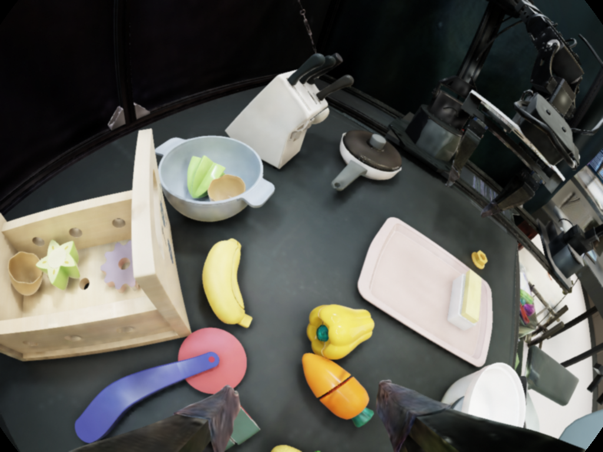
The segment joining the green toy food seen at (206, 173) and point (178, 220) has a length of 6.4 centimetres.
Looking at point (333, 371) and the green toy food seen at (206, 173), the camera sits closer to point (333, 371).
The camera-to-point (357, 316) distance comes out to 21.0 centimetres.
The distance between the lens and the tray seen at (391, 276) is 29.1 centimetres.
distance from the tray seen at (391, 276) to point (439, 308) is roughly 8.1 centimetres
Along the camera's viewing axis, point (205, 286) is 20.2 centimetres out.
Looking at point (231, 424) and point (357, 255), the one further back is point (357, 255).
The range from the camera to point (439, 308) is 27.6 centimetres.
